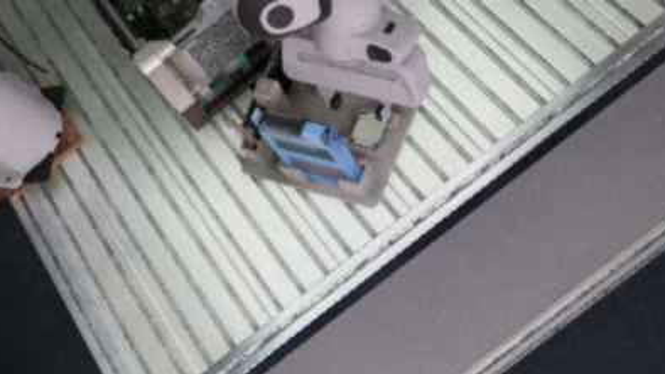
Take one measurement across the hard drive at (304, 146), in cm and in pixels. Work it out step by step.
Actual span: about 12.6 cm
Endpoints: (263, 136), (357, 160)
Apparent span = sqrt((357 - 263)^2 + (160 - 136)^2) = 97 px
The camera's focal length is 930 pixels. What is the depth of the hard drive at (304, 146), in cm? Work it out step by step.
Depth = focal length * actual span / apparent span = 930 * 12.6 / 97 = 120.8 cm
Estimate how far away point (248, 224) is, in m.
1.33
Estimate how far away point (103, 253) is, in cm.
140.8
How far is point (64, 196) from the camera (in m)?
1.48
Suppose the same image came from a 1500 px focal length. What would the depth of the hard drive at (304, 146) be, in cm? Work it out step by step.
Depth = focal length * actual span / apparent span = 1500 * 12.6 / 97 = 194.8 cm
